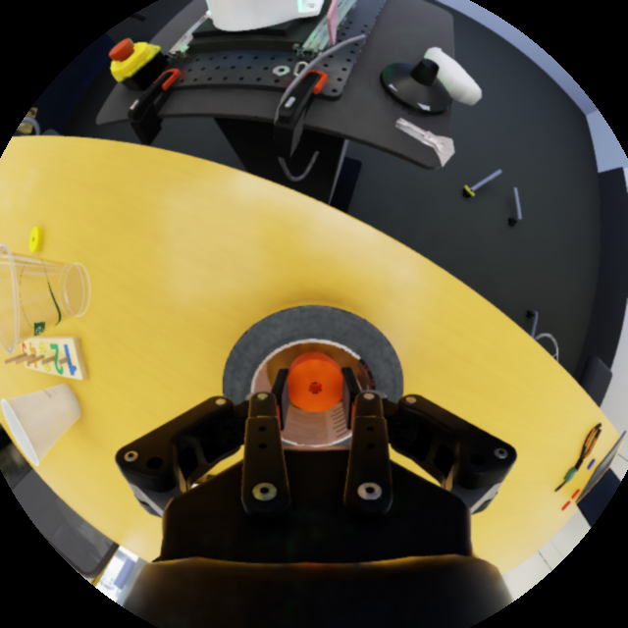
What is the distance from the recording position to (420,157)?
235 mm

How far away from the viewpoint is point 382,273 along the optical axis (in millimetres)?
181

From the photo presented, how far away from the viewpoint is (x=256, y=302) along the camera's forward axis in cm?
18.3

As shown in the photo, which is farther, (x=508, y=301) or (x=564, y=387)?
(x=508, y=301)

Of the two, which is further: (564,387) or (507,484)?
(507,484)

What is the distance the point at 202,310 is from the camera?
18.4cm

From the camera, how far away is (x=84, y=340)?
0.187 meters

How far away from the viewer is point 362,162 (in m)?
1.123

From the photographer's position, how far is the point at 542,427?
0.215m

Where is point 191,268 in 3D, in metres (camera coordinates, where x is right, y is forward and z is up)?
(-0.100, 0.178, 0.037)

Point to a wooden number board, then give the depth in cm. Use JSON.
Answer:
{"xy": [66, 356], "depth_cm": 17.9}

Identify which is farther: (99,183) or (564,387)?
(564,387)

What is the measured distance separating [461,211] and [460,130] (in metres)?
0.636

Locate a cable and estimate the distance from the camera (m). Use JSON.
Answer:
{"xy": [303, 73], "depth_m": 0.178}

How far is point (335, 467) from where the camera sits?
6.2 centimetres

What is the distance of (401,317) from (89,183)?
0.361 m

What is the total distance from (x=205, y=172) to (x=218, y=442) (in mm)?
199

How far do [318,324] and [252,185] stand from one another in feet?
0.406

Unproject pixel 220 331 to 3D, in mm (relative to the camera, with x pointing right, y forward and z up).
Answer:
(-76, 187, -14)

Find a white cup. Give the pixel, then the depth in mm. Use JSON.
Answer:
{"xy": [63, 407], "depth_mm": 168}
